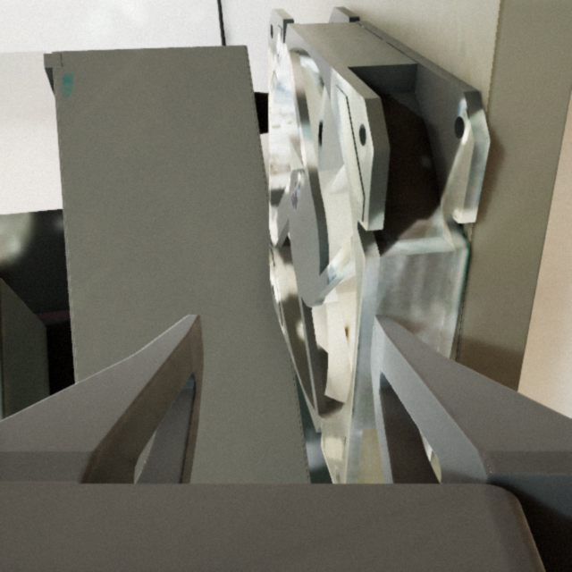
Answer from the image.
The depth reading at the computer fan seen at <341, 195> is 7.6 inches.
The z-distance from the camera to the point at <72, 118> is 12.8 inches.
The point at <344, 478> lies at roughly 7.3 inches from the camera.
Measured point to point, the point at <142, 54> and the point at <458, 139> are 9.7 inches apart.
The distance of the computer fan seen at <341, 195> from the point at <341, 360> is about 2.1 inches.
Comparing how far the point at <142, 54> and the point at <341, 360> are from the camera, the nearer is the point at <341, 360>.
